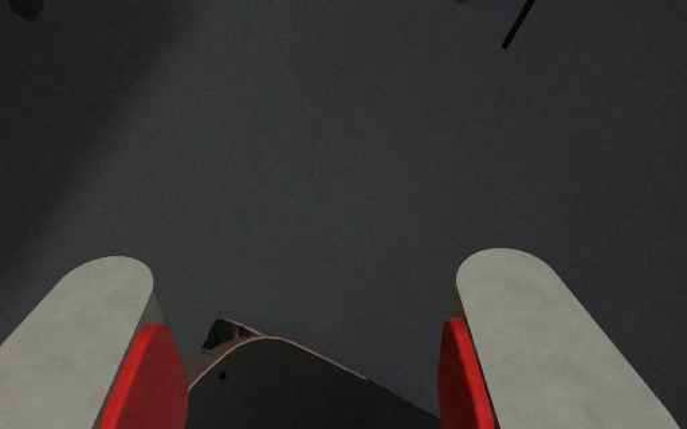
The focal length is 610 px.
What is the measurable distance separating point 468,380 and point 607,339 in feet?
0.08

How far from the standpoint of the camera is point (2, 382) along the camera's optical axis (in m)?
0.10

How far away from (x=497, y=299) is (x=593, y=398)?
23 mm

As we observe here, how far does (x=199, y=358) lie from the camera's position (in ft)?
3.30

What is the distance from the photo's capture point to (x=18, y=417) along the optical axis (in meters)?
0.10

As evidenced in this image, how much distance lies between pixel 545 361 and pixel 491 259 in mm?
24

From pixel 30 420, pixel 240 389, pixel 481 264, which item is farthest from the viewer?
pixel 240 389

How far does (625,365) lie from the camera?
0.326ft

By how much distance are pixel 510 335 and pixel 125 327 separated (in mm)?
67

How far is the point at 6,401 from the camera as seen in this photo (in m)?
0.10

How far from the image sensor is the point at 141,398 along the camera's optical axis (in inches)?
4.18

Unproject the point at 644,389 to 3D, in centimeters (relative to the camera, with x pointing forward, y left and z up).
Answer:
(9.6, -4.7, -2.7)

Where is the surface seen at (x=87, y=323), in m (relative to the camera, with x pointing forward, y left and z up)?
(0.110, 0.046, -0.020)

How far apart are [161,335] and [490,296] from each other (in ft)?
0.20

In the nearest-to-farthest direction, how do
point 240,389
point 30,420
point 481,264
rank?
point 30,420 → point 481,264 → point 240,389

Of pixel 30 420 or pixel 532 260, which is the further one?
pixel 532 260

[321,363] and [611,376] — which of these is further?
[321,363]

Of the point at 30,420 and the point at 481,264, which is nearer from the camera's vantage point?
the point at 30,420

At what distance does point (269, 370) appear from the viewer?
91.7cm

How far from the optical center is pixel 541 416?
9.3cm

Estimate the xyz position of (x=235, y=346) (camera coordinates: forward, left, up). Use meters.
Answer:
(0.904, 0.159, -0.194)

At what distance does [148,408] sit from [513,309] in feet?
0.22

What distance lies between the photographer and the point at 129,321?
0.361 feet
